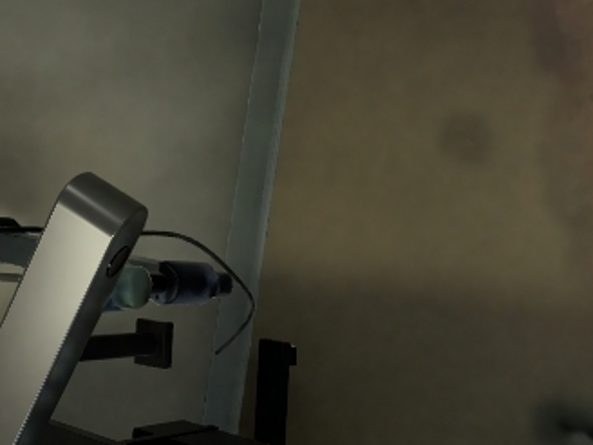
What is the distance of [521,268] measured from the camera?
150.1 centimetres

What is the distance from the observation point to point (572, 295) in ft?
4.730

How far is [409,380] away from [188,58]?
731 millimetres

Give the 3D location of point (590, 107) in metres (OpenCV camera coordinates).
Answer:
(0.477, -0.187, 1.435)

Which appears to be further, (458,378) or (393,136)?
(393,136)

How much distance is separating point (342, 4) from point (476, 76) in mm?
357

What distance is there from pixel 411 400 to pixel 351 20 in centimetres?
75.0

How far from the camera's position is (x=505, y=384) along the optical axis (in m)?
1.511

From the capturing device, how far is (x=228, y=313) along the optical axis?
1845 mm

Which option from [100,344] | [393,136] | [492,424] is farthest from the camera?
[393,136]

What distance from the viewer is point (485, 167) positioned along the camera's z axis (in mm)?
1553

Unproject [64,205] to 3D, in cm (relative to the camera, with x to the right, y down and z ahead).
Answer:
(-9.8, -0.7, 36.8)

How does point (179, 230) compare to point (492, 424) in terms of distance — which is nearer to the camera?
point (492, 424)

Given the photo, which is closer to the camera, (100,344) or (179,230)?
(100,344)

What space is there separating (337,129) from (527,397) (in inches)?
24.93

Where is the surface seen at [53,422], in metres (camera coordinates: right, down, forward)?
(-0.304, 0.250, 1.101)

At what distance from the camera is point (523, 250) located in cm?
150.0

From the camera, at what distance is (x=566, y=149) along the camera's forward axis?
4.783 feet

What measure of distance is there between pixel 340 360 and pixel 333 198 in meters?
0.322

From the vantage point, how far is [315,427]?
1.771 metres

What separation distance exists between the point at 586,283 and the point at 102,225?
119.8cm

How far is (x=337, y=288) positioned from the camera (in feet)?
5.748

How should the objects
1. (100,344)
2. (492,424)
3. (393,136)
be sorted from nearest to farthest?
(100,344) → (492,424) → (393,136)
